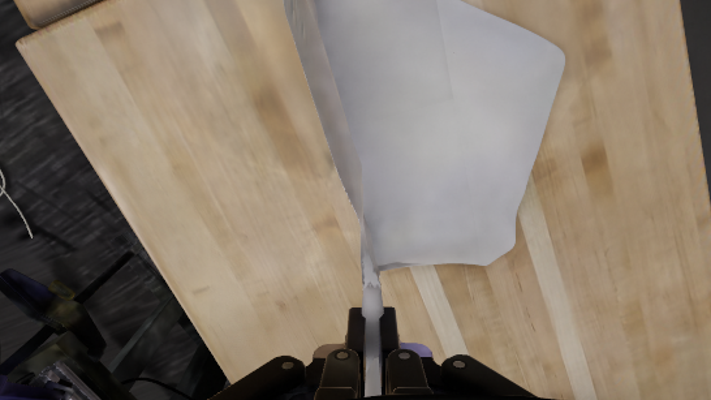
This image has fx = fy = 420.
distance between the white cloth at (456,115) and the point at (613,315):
13 in
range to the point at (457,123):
16 in
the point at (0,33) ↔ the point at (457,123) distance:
61 in
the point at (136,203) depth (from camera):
17 in
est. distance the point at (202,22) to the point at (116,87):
4 in
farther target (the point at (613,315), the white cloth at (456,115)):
the point at (613,315)
